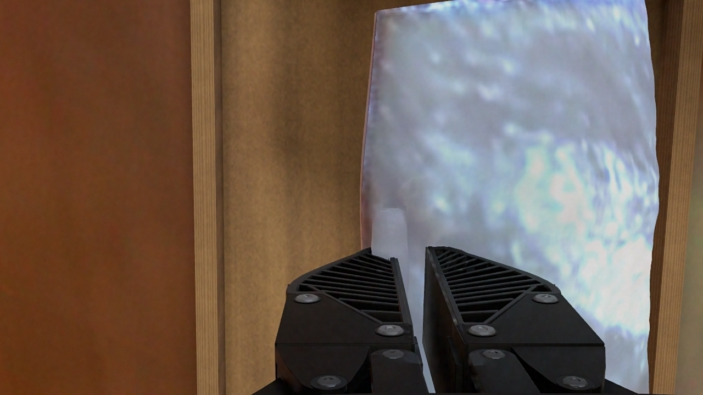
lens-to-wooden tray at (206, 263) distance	29.1 cm
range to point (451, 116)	19.7 cm
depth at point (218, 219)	29.4 cm
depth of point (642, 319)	23.5 cm
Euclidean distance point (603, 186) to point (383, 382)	11.8 cm
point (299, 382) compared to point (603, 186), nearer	point (299, 382)
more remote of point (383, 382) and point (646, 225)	point (646, 225)
